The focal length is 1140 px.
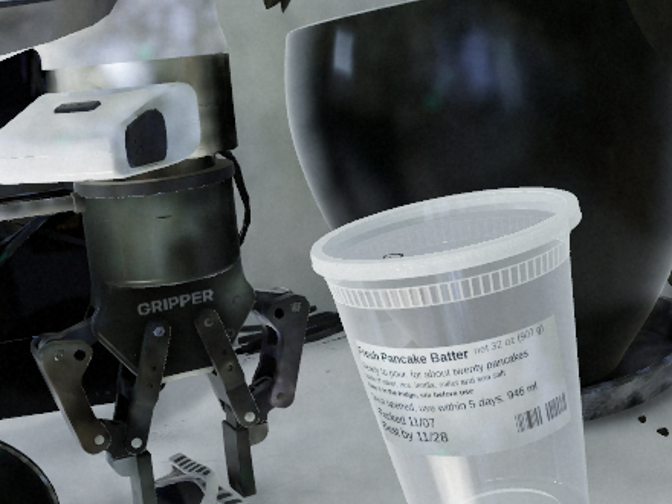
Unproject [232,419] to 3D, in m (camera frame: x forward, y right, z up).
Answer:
(0.583, -0.053, -0.086)

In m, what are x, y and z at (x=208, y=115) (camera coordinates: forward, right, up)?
(0.519, -0.058, 0.063)

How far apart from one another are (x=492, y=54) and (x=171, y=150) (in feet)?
0.542

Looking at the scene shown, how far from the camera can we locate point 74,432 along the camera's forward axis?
0.545 m

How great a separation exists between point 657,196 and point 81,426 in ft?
1.033

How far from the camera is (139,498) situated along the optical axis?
566mm

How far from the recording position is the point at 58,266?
707 mm

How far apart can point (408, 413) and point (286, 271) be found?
46.6 cm

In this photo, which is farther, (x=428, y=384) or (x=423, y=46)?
(x=423, y=46)

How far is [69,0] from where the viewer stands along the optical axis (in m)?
0.461

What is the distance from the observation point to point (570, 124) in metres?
0.562

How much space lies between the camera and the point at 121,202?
1.697ft

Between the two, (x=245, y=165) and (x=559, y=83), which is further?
(x=245, y=165)

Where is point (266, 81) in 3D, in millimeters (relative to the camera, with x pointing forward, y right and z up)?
(908, -56, 136)

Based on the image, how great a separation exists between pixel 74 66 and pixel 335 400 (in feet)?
1.052

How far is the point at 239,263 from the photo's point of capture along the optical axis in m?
0.565

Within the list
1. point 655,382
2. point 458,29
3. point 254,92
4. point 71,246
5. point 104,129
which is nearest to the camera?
point 104,129

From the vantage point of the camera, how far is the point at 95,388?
0.720 meters

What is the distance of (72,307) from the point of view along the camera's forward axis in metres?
0.712

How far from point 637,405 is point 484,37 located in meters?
0.225

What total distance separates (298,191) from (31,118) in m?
0.447

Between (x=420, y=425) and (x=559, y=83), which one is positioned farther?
(x=559, y=83)

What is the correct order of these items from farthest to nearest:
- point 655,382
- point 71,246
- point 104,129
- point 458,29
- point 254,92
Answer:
point 254,92, point 71,246, point 655,382, point 458,29, point 104,129
